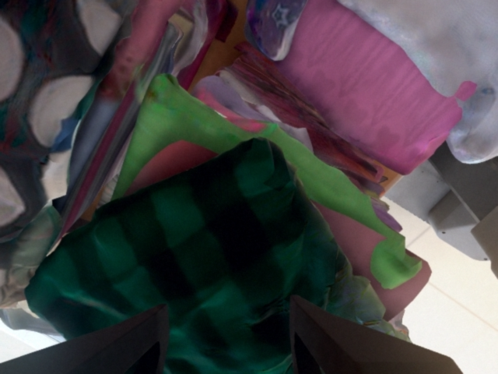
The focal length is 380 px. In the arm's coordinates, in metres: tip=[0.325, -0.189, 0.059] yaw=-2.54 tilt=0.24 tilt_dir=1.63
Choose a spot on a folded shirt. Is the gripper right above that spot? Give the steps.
Folded shirt: pixel (359, 108)
Spot straight below the gripper: (248, 233)
Offset right in the picture ~ 0.064 m
Offset up in the picture ~ 0.039 m
Picture right, in the arm's axes = (cos(yaw), sin(yaw)) = (cos(-2.54), sin(-2.54)) = (-0.824, -0.566)
Picture up, in the arm's axes = (-sin(yaw), cos(yaw)) = (0.566, -0.824)
Move = offset right * picture right + offset up * picture up = 0.064 * (-0.824, -0.566) + 0.039 * (0.566, -0.824) = (-0.031, -0.068) m
New position = tip + move = (0.325, -0.189) + (-0.031, -0.068) = (0.294, -0.257) m
Length of the move = sqrt((-0.031)**2 + (-0.068)**2) = 0.075 m
Lined up (within 0.02 m)? 0.075 >= 0.02, so no
